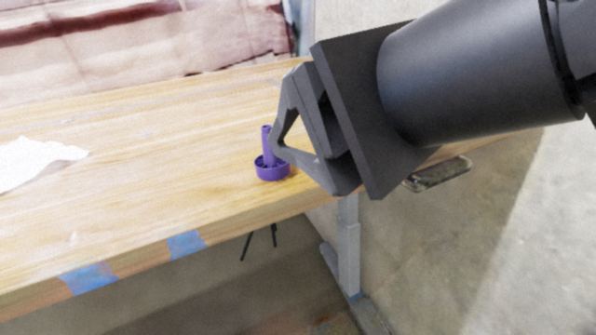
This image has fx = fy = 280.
The white tissue paper at (26, 159) has a depth from the camera of 374 mm.
In camera coordinates, the point at (268, 16) has a depth of 874 mm.
The actual distance between the point at (593, 225) and the point at (62, 153) is close to 703 mm.
Relative to the camera, the point at (302, 237) sits at a depth of 1411 mm.
The distance from the camera to the point at (593, 225) is 346 mm.
Measured in 3D, the distance from the white tissue paper at (26, 159) to the point at (268, 16) is 739 mm.
The depth of the point at (234, 127) is 402 mm.
The distance separating the point at (302, 237) and the point at (586, 6) is roughly 1405 mm.
